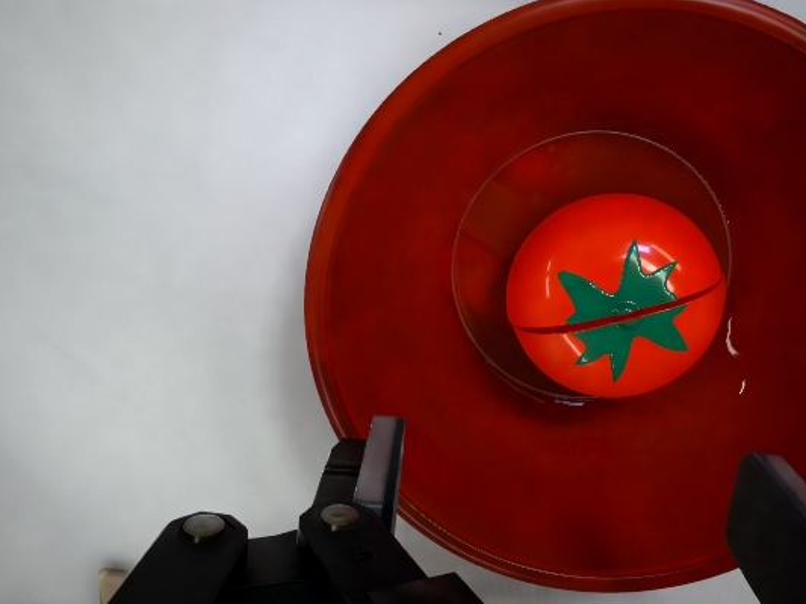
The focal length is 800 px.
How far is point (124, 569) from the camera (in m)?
0.301
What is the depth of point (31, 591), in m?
0.308
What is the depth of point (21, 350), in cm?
27.8
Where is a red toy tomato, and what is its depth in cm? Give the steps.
Position in the image: (572, 262)
Endpoints: (508, 280), (701, 231)
Apparent size = √((701 - 508)² + (280 - 231)²) = 199 px
True size ≈ 5.3 cm
Depth = focal length · true size / apparent size = 800 · 5.3 / 199 = 21.3 cm
